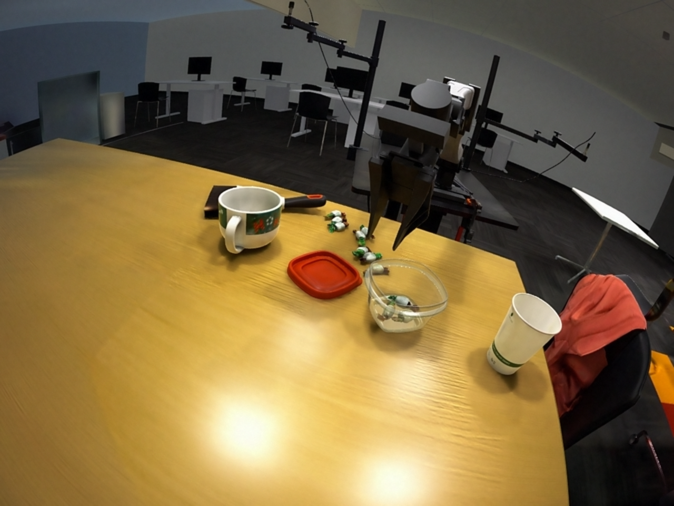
Question: Please give distance of the coral cloth at pixel <583, 328> from the white paper cup at pixel <517, 338>.
A) 37 centimeters B) 24 centimeters
Answer: A

Question: What's the z-distance of the clear plastic container at pixel <399, 281> from the camera?
A) 49 centimeters B) 18 centimeters C) 25 centimeters D) 35 centimeters
Answer: A

Question: Distance of the coral cloth at pixel <583, 328> from the lens?
A) 25 centimeters B) 53 centimeters C) 234 centimeters D) 112 centimeters
Answer: B

Question: What's the z-distance of the white paper cup at pixel <517, 338> from the camera?
A) 16 centimeters B) 36 centimeters
Answer: B

